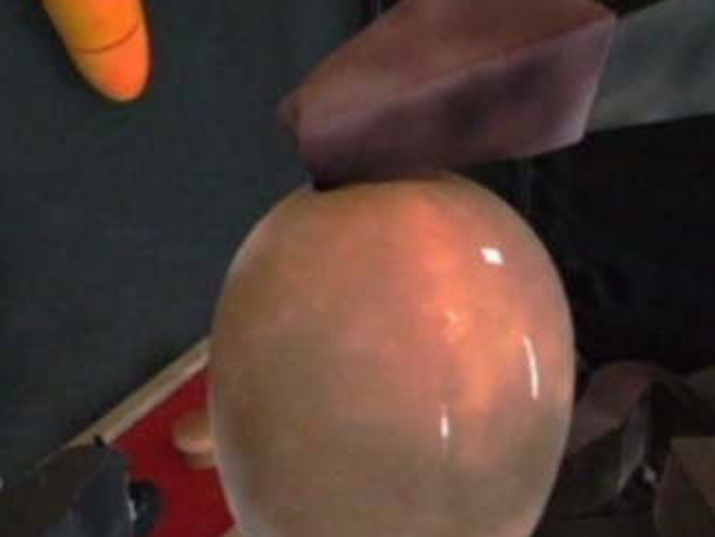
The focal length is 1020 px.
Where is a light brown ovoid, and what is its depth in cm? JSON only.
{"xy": [368, 381], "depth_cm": 9.8}
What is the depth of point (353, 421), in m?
0.099
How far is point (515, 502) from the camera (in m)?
0.110
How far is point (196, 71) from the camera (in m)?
0.472
